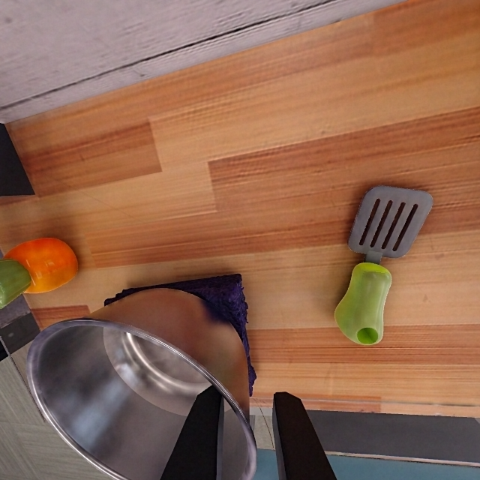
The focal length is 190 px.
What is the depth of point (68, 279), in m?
0.147
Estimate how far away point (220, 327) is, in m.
0.100
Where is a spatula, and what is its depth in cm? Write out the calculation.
Location: (350, 316)
Endpoints: (346, 335), (402, 188)
Apparent span = √((402 − 346)² + (335 − 188)²) = 157 px
Real span ≈ 8.5 cm
Depth = focal length × real span / apparent span = 190 × 8.5 / 157 = 10.3 cm
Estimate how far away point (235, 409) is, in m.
0.070
